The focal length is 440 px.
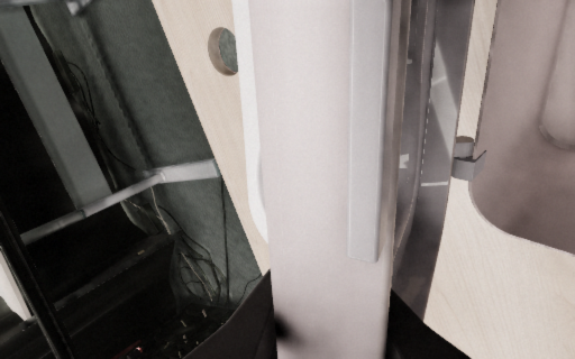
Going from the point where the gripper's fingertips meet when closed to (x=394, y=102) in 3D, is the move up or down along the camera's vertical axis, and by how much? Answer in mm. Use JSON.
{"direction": "up", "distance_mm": 36}

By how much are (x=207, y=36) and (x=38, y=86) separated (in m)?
1.39

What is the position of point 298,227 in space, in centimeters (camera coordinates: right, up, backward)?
(0.2, -0.7, -6.8)

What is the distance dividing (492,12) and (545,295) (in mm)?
220

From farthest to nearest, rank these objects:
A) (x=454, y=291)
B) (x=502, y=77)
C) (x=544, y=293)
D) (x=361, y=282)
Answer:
(x=454, y=291), (x=544, y=293), (x=502, y=77), (x=361, y=282)

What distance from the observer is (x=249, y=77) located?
17.1 cm

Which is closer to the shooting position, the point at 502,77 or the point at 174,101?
the point at 502,77

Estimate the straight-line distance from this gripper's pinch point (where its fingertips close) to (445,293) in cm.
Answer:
33.3

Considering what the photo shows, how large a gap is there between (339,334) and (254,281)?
67.57 inches

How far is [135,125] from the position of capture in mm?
1859

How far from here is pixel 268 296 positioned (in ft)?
0.29

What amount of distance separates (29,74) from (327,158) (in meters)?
1.81

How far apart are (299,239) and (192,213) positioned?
5.975 ft

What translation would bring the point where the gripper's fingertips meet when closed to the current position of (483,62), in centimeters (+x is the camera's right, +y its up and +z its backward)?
(12.9, 11.0, -19.6)

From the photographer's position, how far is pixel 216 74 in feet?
1.61

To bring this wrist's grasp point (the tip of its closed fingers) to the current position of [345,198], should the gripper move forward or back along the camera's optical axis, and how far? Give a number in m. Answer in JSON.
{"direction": "back", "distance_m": 0.052}

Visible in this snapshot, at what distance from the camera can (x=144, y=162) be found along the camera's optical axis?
1.93m

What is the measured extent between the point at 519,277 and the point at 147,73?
5.120 feet

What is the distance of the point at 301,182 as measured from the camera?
6.4 cm

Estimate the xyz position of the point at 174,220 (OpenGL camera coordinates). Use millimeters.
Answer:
(-496, -180, -1938)

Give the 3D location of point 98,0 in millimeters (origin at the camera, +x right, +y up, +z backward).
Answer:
(-721, 682, -1679)

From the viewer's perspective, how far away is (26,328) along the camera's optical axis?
4.974 ft

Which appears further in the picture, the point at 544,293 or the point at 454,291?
the point at 454,291

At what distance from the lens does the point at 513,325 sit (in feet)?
1.23

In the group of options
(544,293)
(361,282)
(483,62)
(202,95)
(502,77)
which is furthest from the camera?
(202,95)

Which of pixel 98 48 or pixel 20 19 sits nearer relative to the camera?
pixel 20 19

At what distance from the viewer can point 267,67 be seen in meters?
0.06
